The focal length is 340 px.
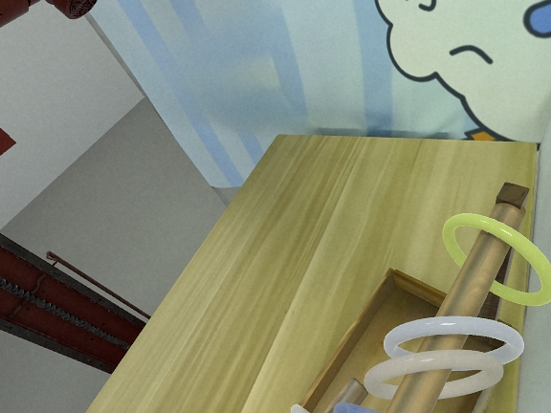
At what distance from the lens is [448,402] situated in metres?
0.334

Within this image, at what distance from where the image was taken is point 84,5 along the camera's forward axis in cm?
54.4

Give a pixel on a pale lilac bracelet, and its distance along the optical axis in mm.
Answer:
[503,355], 178 mm

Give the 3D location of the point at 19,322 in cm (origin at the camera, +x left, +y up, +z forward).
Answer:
(52.1, -23.9, 74.8)

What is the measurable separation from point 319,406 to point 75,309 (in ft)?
2.250

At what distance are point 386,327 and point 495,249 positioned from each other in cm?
25.8

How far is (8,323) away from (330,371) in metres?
0.658

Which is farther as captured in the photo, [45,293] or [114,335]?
[114,335]

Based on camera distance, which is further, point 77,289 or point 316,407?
point 77,289

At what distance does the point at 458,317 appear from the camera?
15.8 centimetres

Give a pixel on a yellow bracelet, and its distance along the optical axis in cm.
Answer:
[526, 297], 19.7 cm

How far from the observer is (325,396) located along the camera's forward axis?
384mm

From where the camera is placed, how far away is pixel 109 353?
921 millimetres

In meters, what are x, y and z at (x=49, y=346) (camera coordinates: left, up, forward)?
(0.474, -0.297, 0.766)

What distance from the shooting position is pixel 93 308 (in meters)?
0.869

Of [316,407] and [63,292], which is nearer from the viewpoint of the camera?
[316,407]

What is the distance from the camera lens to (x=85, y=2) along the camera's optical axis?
0.545 m

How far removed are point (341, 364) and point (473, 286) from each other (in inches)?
10.45

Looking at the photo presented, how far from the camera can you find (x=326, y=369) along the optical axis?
1.224 ft
